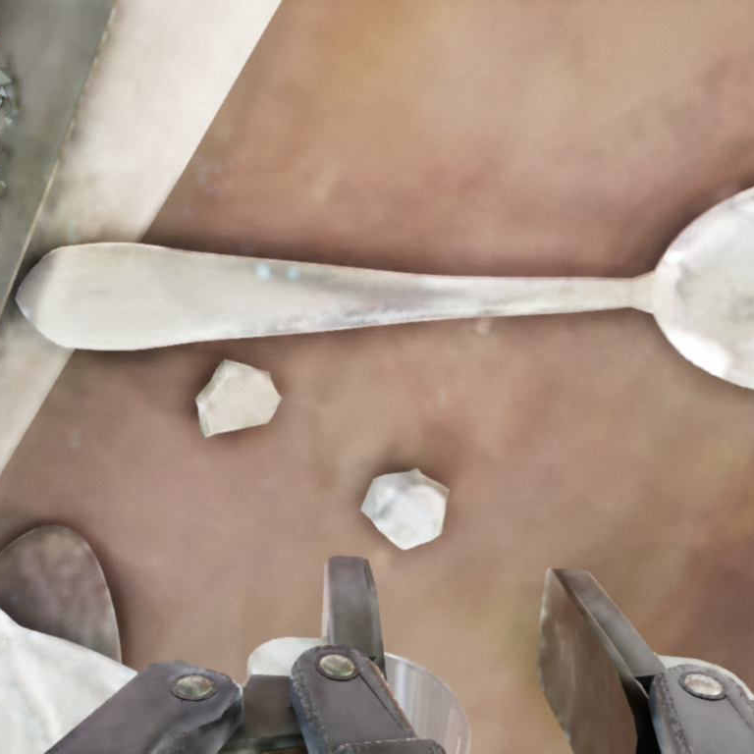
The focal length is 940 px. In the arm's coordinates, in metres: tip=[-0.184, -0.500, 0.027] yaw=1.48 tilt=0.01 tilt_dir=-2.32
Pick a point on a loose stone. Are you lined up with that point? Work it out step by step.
Loose stone: at (390, 506)
Spot straight below the gripper: (419, 531)
Offset right in the image ≈ -0.006 m
Offset up in the image ≈ 0.004 m
Image right, in the arm's axes = (cos(yaw), sin(yaw)) = (cos(1.48), sin(1.48)) = (0.091, 0.996)
Image up, in the arm's axes = (-sin(yaw), cos(yaw)) = (-0.996, 0.091)
Move = offset right × image right + offset up × image up = -0.006 × (0.091, 0.996) + 0.004 × (-0.996, 0.091) = (-0.005, -0.006) m
Target = tip + move = (-0.184, -0.500) + (-0.005, -0.006) = (-0.189, -0.506) m
Distance to move = √((-0.005)² + (-0.006)²) = 0.008 m
Lined up (within 0.02 m)? 0.008 < 0.02, so yes
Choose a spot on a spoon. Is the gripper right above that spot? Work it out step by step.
Spoon: at (699, 317)
Spot straight below the gripper: (419, 531)
Offset right in the image ≈ 0.056 m
Offset up in the image ≈ 0.048 m
Image right, in the arm's axes = (cos(yaw), sin(yaw)) = (cos(1.48), sin(1.48)) = (0.091, 0.996)
Image up, in the arm's axes = (-sin(yaw), cos(yaw)) = (-0.996, 0.091)
Move = offset right × image right + offset up × image up = 0.056 × (0.091, 0.996) + 0.048 × (-0.996, 0.091) = (-0.043, 0.060) m
Target = tip + move = (-0.184, -0.500) + (-0.043, 0.060) = (-0.227, -0.440) m
Distance to move = √((-0.043)² + 0.060²) = 0.074 m
Lined up (within 0.02 m)? 0.074 ≥ 0.02, so no
